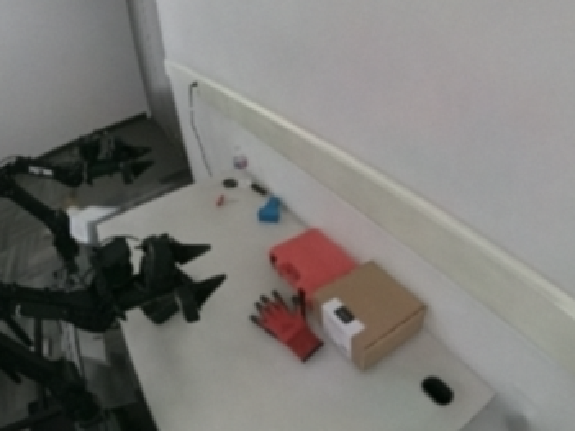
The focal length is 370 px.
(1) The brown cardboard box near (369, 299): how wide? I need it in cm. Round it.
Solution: 25 centimeters
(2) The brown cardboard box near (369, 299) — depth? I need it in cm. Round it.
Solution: 100 centimeters
